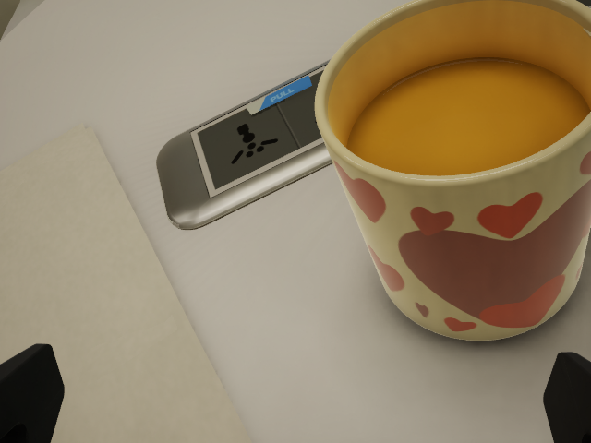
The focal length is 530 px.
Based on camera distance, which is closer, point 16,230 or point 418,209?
point 418,209

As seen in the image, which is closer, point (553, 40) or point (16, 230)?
point (553, 40)

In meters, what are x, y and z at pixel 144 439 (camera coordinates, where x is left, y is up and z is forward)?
(0.063, -0.090, 0.219)

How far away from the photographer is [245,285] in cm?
25.1

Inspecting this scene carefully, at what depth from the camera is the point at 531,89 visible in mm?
171

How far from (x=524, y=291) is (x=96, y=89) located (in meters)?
0.349

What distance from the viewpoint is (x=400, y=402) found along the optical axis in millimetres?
197

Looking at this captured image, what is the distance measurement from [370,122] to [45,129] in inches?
11.79

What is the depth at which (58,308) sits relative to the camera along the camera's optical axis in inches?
10.90

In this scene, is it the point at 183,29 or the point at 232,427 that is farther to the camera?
the point at 183,29

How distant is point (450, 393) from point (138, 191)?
8.31 inches

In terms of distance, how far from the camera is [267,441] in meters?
0.204

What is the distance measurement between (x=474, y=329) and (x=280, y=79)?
210 millimetres

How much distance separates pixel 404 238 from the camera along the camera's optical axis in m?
0.155

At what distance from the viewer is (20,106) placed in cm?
42.8

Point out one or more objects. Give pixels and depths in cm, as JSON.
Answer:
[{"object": "cream rectangular sheet", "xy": [127, 350], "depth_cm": 24.8}, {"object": "table power strip", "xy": [193, 173], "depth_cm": 30.3}]

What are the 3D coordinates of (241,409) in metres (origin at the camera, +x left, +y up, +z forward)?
(0.022, -0.076, 0.215)

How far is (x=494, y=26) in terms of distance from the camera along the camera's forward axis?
0.174 m
